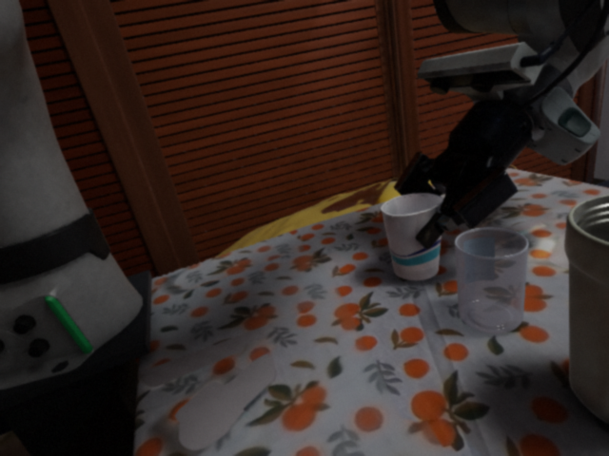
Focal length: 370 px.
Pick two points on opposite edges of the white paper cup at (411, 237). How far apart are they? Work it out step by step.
True size ≈ 10.3 cm
Endpoints: (411, 193), (411, 280)
Size in pixels = 280 − 193 = 87 px
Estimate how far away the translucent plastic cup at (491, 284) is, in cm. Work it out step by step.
True size ≈ 9.6 cm
Endpoints: (491, 227), (491, 333)
Size in pixels = 333 − 227 = 106 px
Distance = focal length × true size / size in pixels = 370 × 9.6 / 106 = 33.5 cm
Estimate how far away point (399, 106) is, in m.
1.08
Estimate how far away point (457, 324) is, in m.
0.35
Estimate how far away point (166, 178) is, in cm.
96.1
